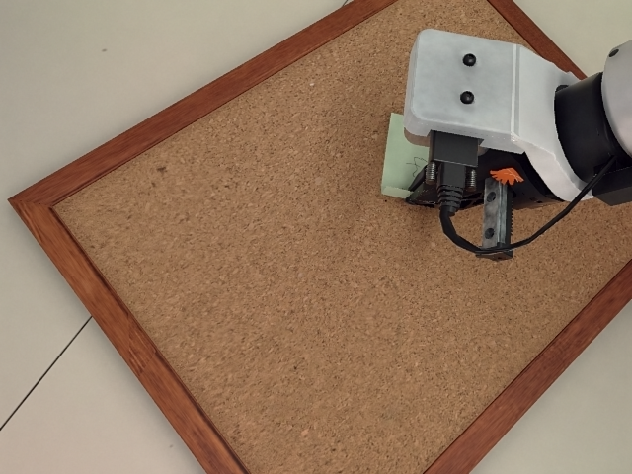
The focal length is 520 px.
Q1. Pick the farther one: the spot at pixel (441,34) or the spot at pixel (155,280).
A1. The spot at pixel (155,280)

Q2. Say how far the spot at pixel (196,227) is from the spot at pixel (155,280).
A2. 41 mm

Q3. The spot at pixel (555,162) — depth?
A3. 235 mm

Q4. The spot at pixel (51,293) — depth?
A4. 314 mm

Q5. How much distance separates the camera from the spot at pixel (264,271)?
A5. 327 mm

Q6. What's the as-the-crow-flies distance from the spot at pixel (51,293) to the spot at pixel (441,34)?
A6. 262 mm

